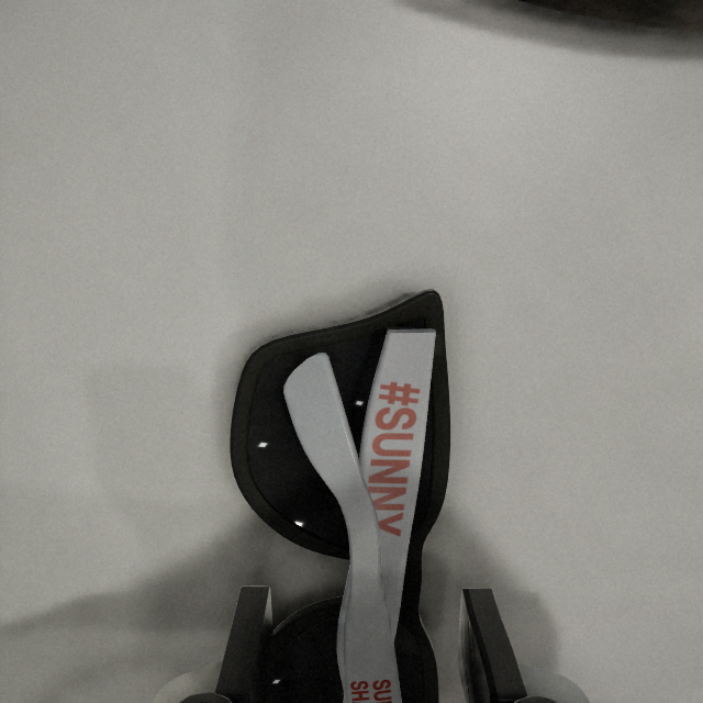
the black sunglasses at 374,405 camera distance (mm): 141
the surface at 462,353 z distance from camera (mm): 161
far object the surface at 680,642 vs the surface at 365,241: surface at 680,642
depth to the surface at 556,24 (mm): 143
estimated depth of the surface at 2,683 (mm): 183
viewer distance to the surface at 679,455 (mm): 168
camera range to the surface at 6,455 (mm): 166
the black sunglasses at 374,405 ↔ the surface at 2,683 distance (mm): 127
